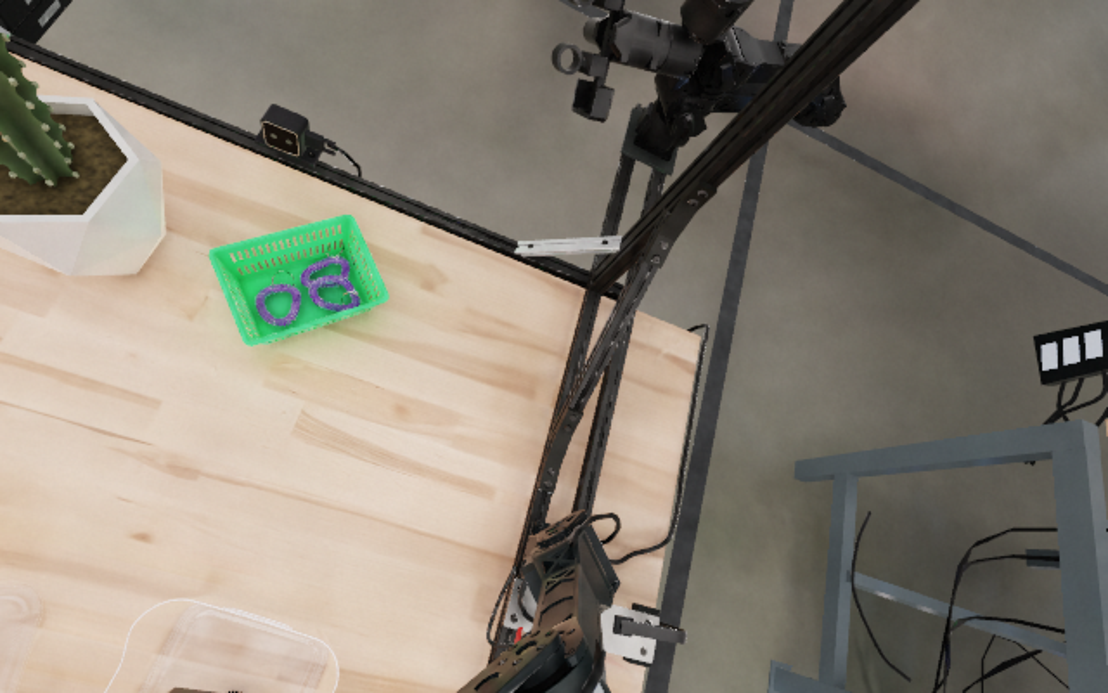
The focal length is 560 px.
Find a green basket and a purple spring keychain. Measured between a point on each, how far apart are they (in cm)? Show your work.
Green basket: pixel (241, 283), depth: about 64.7 cm
Purple spring keychain: pixel (295, 291), depth: about 65.2 cm
Offset across the image: about 6.1 cm
Depth offset = 65.2 - 64.7 = 0.5 cm
Straight-line distance = sqrt(offset across the image^2 + depth offset^2) = sqrt(6.1^2 + 0.5^2) = 6.1 cm
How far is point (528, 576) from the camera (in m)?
0.498
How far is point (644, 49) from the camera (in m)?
0.652
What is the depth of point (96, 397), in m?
0.572
